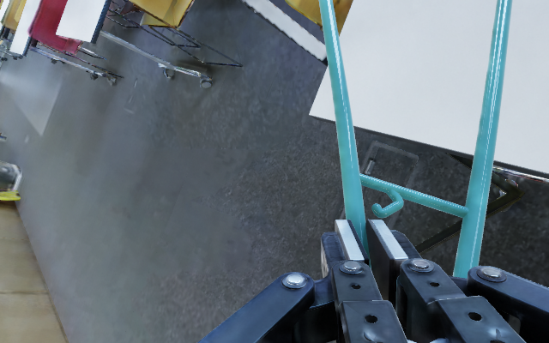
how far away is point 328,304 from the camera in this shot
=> 4.3 in or so.
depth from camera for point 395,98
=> 22.2 in.
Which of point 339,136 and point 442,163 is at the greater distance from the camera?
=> Point 442,163 is more distant.
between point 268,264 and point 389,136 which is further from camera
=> Point 268,264 is the farther one.
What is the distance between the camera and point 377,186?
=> It's roughly 6.6 in from the lens.
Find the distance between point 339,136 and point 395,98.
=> Looks like 16.5 in.
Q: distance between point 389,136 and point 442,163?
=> About 30.2 in apart.
